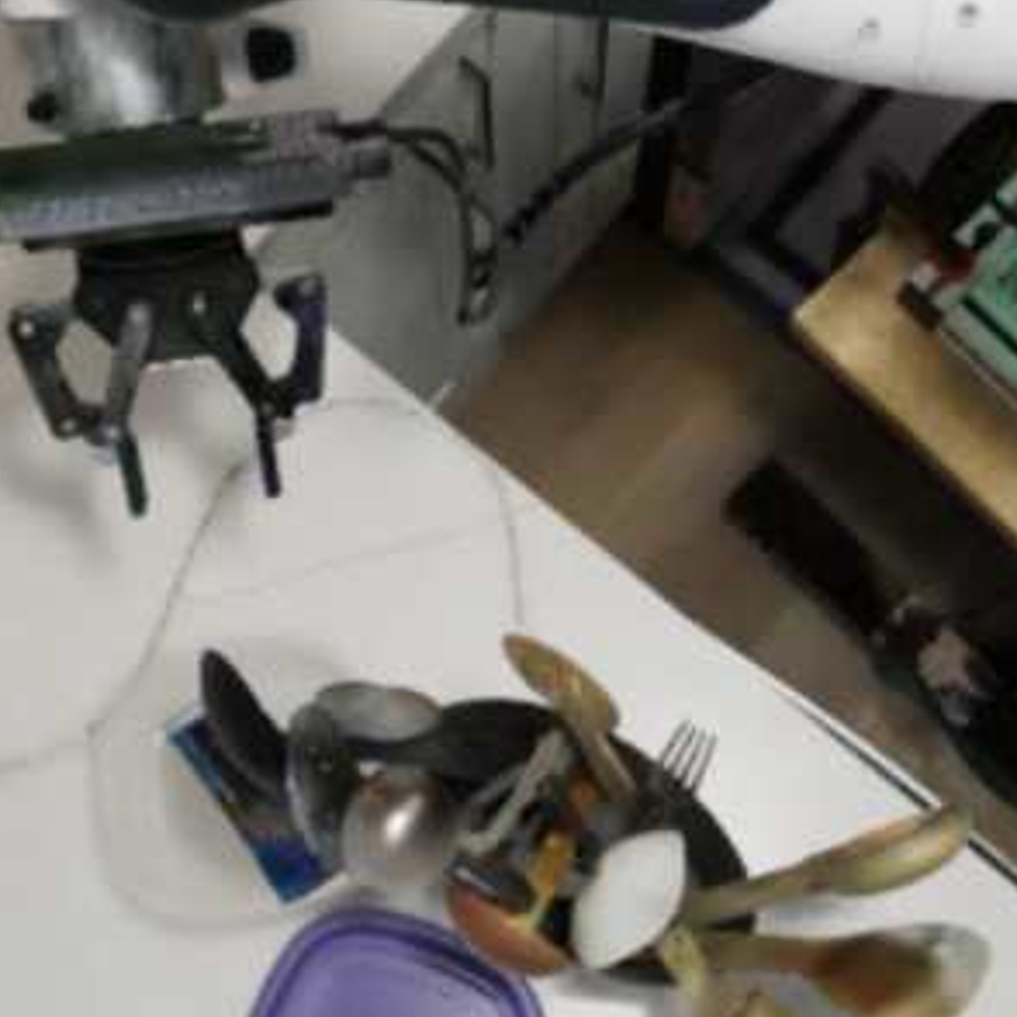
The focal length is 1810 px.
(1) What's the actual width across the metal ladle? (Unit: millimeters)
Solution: 61 millimeters.
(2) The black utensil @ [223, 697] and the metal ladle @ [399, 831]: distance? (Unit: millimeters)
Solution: 100 millimeters.
